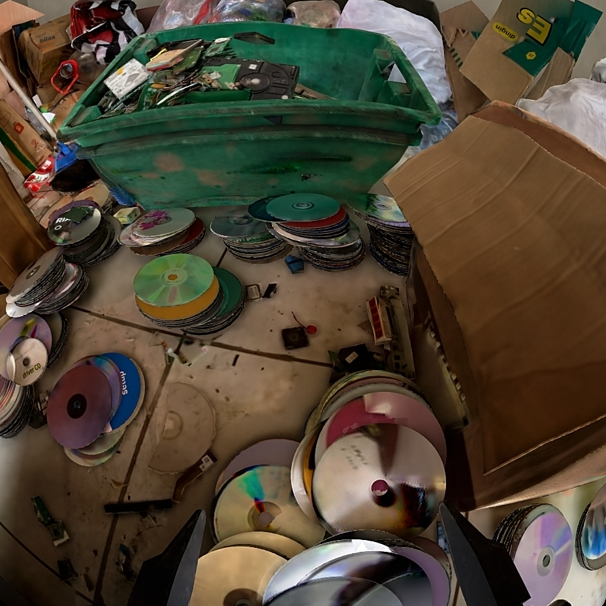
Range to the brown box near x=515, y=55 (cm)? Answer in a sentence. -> It's 35.5 centimeters away.
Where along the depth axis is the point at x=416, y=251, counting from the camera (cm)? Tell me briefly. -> 39.1 centimeters from the camera.
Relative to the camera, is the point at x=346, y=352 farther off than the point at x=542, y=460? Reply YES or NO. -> YES
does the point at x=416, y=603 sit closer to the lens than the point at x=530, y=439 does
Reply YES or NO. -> NO
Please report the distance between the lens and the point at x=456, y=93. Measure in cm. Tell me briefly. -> Approximately 62.1 centimeters.
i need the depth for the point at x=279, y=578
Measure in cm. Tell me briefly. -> Somewhere near 15.0 centimeters.
